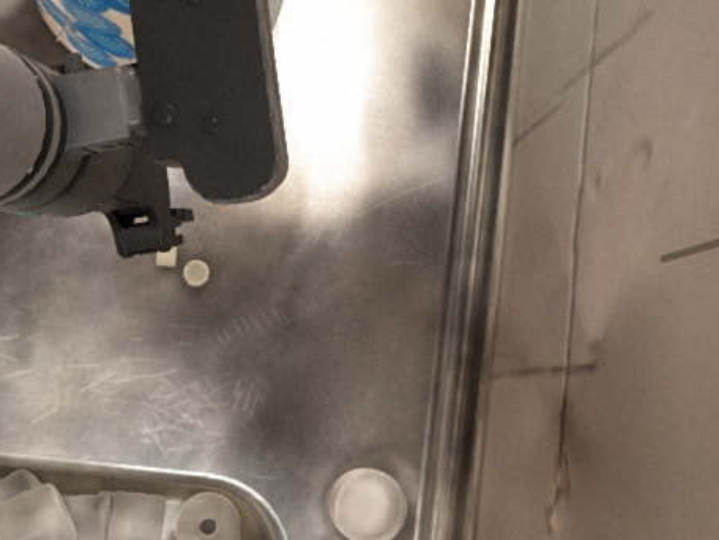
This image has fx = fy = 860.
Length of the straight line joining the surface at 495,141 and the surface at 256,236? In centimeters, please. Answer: Roughly 20.9 cm.
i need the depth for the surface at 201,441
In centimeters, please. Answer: Roughly 65.2 cm.
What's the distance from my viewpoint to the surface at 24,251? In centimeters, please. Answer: Roughly 64.7 cm.
